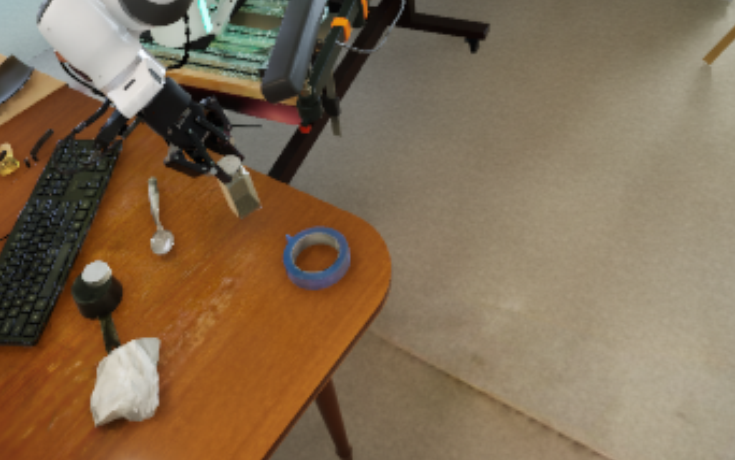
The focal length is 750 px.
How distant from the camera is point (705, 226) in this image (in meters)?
2.107

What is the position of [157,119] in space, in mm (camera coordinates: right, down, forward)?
(-301, -159, 1073)

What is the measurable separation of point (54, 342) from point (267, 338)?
0.344 m

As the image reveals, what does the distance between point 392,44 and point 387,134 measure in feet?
1.596

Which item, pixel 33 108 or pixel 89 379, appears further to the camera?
pixel 33 108

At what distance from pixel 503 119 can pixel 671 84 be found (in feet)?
1.862

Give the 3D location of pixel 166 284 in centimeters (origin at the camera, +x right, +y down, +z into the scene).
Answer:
(-32.9, 9.0, 122.5)

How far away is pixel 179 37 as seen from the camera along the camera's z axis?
1502 mm

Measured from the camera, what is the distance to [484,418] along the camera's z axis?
5.993 feet

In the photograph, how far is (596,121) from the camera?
2.419 metres

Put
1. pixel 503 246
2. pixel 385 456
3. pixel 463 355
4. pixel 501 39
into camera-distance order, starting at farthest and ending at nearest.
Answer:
1. pixel 501 39
2. pixel 503 246
3. pixel 463 355
4. pixel 385 456

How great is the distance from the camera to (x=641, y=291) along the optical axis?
2.000 meters

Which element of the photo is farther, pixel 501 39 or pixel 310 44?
pixel 501 39

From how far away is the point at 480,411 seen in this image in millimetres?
1839

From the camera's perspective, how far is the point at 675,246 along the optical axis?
6.818ft

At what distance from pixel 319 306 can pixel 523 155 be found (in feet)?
4.498

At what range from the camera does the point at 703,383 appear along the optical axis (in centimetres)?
181.7

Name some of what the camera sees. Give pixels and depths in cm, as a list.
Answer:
- container (243, 192): 119.4 cm
- black curved tray (1, 78): 162.3 cm
- black keyboard (22, 312): 120.0 cm
- blue tape roll (304, 278): 116.8 cm
- white crumpled paper (136, 360): 108.0 cm
